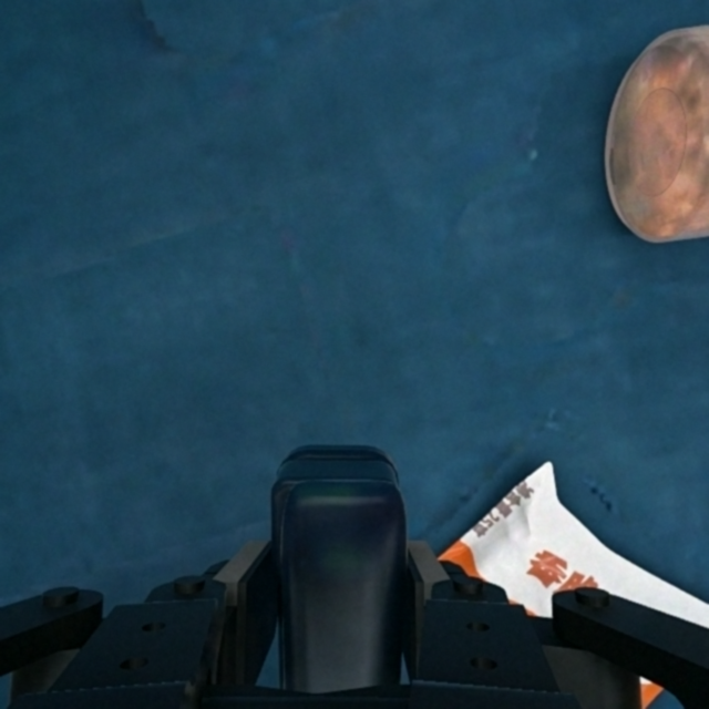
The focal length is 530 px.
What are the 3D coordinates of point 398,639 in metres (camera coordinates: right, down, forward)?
(0.008, 0.054, 0.099)

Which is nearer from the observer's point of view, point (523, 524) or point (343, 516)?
point (343, 516)

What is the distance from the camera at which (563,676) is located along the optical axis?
2.98 inches

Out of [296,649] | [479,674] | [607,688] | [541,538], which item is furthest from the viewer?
[541,538]

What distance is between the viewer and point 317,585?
3.87 inches

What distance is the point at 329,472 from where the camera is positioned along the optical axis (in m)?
0.113

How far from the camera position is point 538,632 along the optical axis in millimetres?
82

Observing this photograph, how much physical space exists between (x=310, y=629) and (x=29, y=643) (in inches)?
1.83

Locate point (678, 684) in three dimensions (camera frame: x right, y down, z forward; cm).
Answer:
(3.8, 3.9, 6.2)

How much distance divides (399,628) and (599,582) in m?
0.165

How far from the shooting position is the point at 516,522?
22.3 centimetres

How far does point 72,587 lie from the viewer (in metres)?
0.083

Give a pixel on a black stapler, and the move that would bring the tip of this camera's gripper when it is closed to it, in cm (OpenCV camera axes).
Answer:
(337, 507), offset (0.1, -2.6, -2.2)

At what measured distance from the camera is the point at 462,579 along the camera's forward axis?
0.087m

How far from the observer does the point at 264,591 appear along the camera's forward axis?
0.111 metres

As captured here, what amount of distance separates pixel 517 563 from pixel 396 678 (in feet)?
0.458

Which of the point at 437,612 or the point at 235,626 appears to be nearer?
the point at 437,612

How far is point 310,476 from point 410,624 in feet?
0.112
